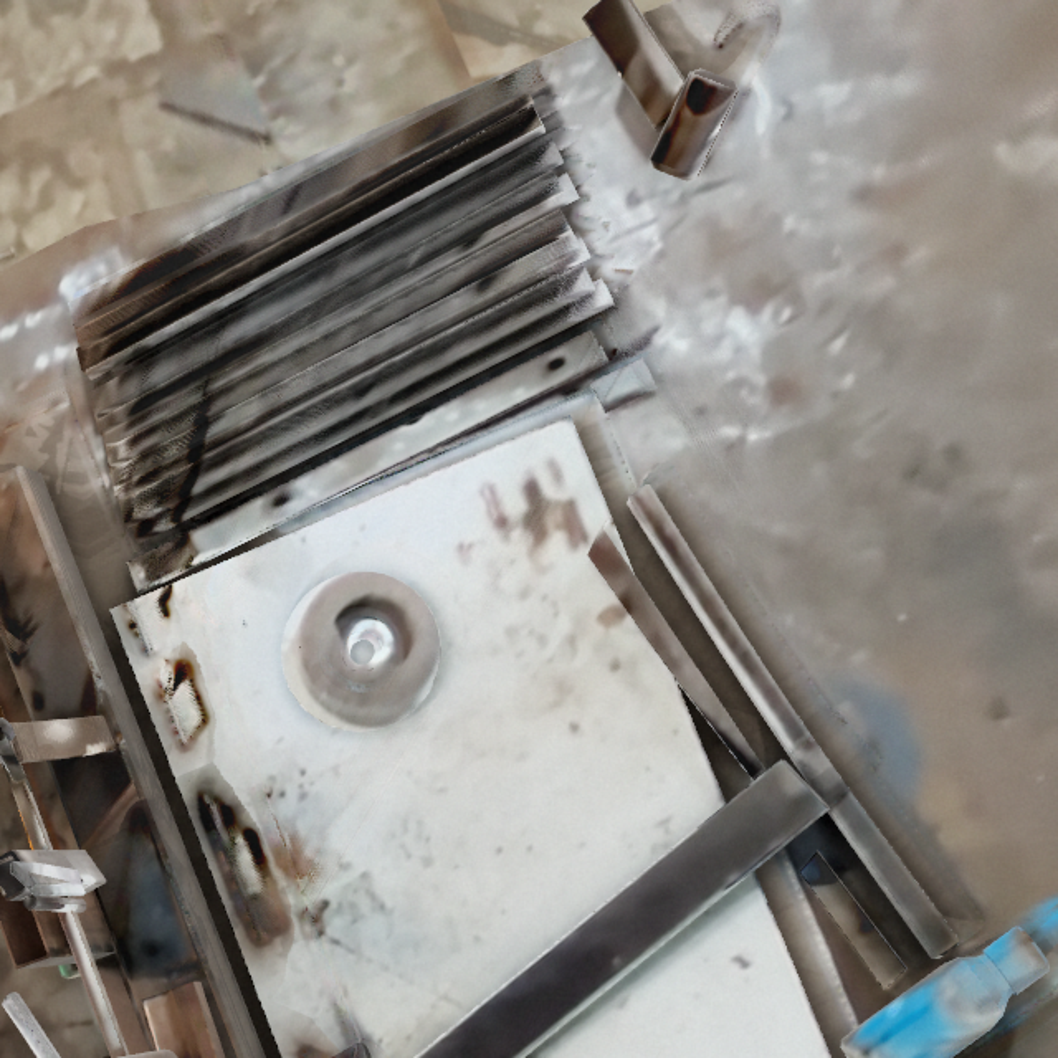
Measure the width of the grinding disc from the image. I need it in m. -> 0.10 m
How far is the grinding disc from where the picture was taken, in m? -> 1.40 m
